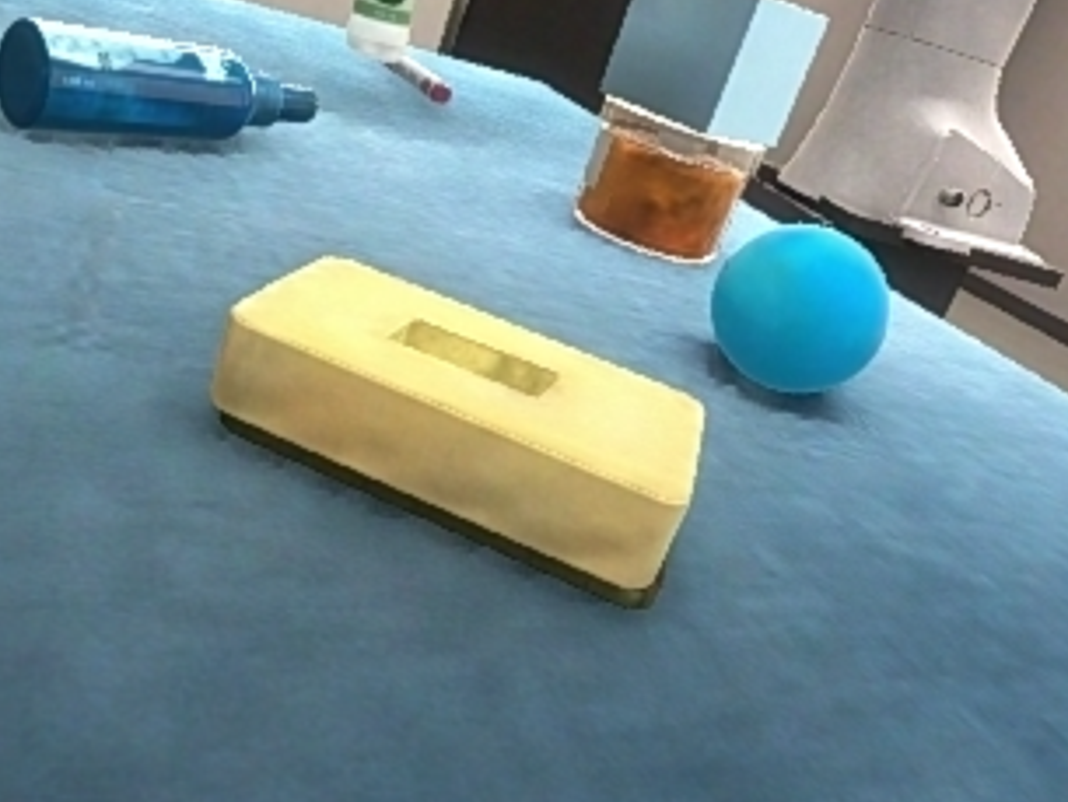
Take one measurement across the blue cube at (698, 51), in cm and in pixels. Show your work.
True size ≈ 9.5 cm
Edge pixels: (623, 24), (798, 87)
Apparent size = √((798 - 623)² + (87 - 24)²) = 186 px
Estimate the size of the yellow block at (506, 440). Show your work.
True size ≈ 10.6 cm
Edge pixels: (224, 328), (686, 512)
Apparent size = √((686 - 224)² + (512 - 328)²) = 497 px
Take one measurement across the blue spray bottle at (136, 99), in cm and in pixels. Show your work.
True size ≈ 4.1 cm
Edge pixels: (133, 135), (143, 35)
Apparent size = √((143 - 133)² + (135 - 35)²) = 100 px
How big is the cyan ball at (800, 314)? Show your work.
True size ≈ 6.0 cm
Edge pixels: (800, 224), (800, 391)
Apparent size = 391 - 224 = 167 px
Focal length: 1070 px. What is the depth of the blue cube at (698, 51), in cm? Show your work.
Distance = focal length · true size / apparent size = 1070 · 9.5 / 186 = 54.7 cm
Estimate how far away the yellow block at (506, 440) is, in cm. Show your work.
Distance = focal length · true size / apparent size = 1070 · 10.6 / 497 = 22.8 cm
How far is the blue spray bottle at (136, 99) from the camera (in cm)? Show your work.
Distance = focal length · true size / apparent size = 1070 · 4.1 / 100 = 43.9 cm
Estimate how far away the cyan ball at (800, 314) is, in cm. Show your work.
Distance = focal length · true size / apparent size = 1070 · 6.0 / 167 = 38.4 cm
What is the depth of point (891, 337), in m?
0.532
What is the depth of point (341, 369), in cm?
23.1
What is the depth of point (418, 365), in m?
0.242
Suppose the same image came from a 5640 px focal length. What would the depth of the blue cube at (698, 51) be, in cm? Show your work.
Distance = focal length · true size / apparent size = 5640 · 9.5 / 186 = 288.1 cm
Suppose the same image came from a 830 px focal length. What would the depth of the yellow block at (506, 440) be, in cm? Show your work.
Distance = focal length · true size / apparent size = 830 · 10.6 / 497 = 17.7 cm
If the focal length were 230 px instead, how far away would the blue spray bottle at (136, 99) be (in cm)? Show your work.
Distance = focal length · true size / apparent size = 230 · 4.1 / 100 = 9.4 cm
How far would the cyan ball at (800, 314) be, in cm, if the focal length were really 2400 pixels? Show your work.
Distance = focal length · true size / apparent size = 2400 · 6.0 / 167 = 86.2 cm
